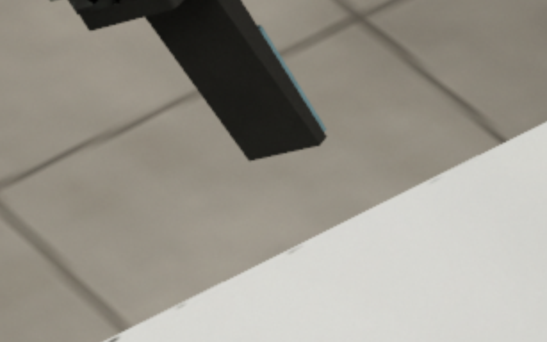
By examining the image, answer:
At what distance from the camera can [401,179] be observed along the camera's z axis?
317.9 centimetres

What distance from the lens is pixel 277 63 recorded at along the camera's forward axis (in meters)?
1.208

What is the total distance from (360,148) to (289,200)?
0.264 ft

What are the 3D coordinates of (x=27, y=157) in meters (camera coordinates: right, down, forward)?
(-0.192, -0.010, 3.219)

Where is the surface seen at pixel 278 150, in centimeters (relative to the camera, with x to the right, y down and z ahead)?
(0.2, -0.6, 122.7)

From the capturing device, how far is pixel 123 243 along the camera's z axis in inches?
123.51

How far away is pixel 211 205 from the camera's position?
10.385 ft

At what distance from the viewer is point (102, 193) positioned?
318.2 cm

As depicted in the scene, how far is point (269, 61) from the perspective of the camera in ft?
3.957

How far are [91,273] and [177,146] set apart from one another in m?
0.157

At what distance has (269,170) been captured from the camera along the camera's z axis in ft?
10.479

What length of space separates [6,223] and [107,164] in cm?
10.0

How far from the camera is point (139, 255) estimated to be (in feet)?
10.254

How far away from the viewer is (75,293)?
10.160ft

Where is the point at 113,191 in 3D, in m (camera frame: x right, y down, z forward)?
(-0.124, 0.016, 3.183)

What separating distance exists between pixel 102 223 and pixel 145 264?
0.059 metres
